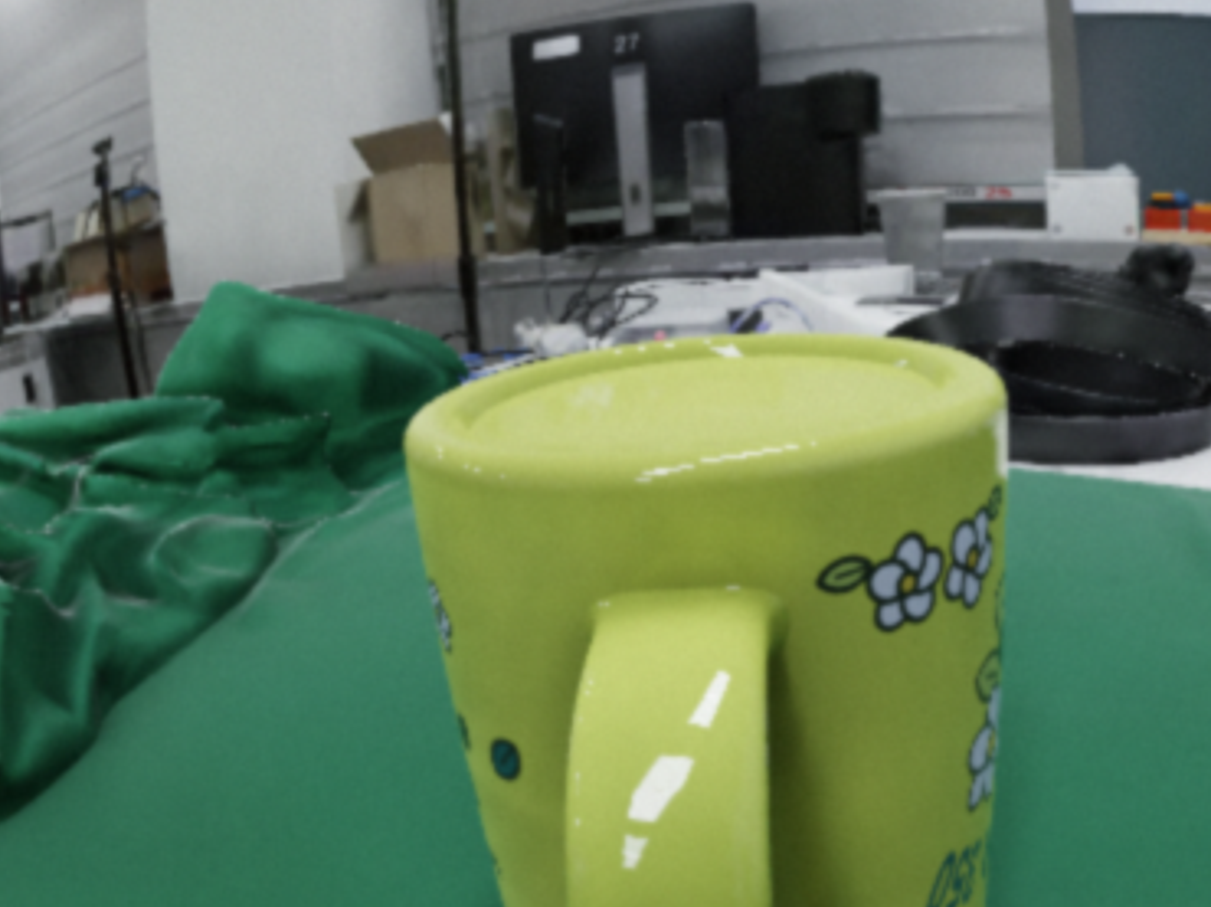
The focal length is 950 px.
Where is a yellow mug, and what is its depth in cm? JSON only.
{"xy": [796, 790], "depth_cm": 10.5}
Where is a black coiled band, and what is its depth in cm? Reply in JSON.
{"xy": [1192, 368], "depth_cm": 47.1}
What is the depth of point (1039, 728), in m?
0.21
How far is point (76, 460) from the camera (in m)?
0.40
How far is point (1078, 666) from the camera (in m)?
0.23
